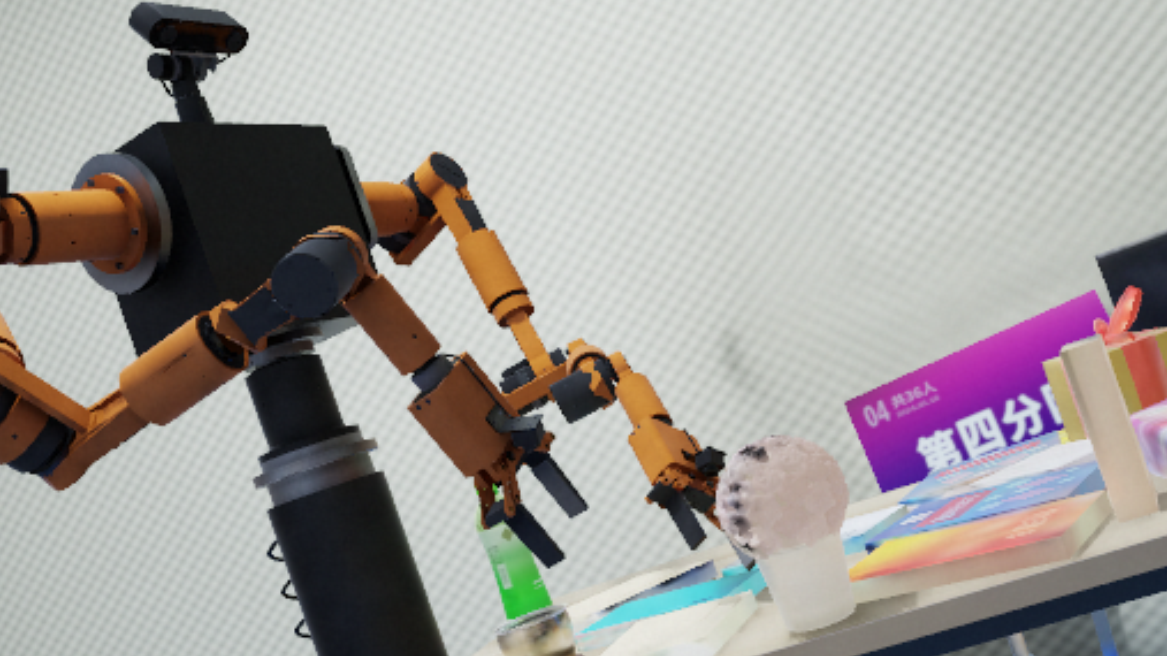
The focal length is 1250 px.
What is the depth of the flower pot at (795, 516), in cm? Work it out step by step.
Physical size ≈ 17.4 cm
Opposite edges: (778, 435), (790, 630)
Size in pixels = √((790 - 778)² + (630 - 435)²) = 195 px
Distance from the camera = focal length × physical size / size in pixels = 1250 × 17.4 / 195 = 111.5 cm
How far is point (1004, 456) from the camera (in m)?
1.638
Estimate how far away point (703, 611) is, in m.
1.273
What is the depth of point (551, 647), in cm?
127.8
